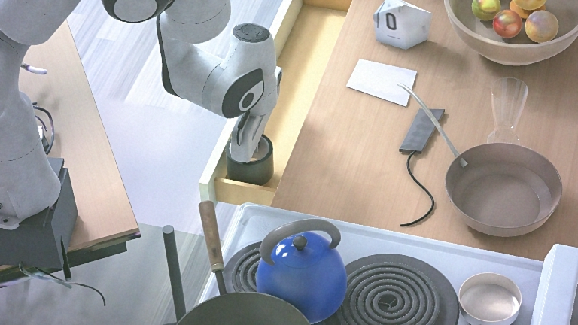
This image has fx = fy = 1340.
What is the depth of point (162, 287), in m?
3.497
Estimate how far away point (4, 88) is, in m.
2.192
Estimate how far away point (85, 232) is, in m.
2.618
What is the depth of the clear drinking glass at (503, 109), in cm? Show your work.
Physical size ≈ 5.5 cm
Endpoints: (492, 109), (522, 111)
Size in the image = sqrt((522 - 492)^2 + (111 - 109)^2) = 30 px
Distance = focal length * physical size / size in the image = 1340 * 5.5 / 30 = 245.7 cm
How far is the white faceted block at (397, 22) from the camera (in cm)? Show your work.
Physical size ≈ 12.4 cm
Endpoints: (373, 16), (428, 32)
Size in the image = sqrt((428 - 373)^2 + (32 - 16)^2) = 57 px
Distance = focal length * physical size / size in the image = 1340 * 12.4 / 57 = 291.5 cm
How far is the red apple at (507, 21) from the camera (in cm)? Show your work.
Physical size ≈ 5.6 cm
Endpoints: (507, 9), (507, 38)
Size in the image = 38 - 9 = 29 px
Distance = focal length * physical size / size in the image = 1340 * 5.6 / 29 = 258.8 cm
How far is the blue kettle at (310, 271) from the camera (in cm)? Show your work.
Physical size ≈ 14.7 cm
Endpoints: (257, 271), (346, 271)
Size in the image = 346 - 257 = 89 px
Distance = focal length * physical size / size in the image = 1340 * 14.7 / 89 = 221.3 cm
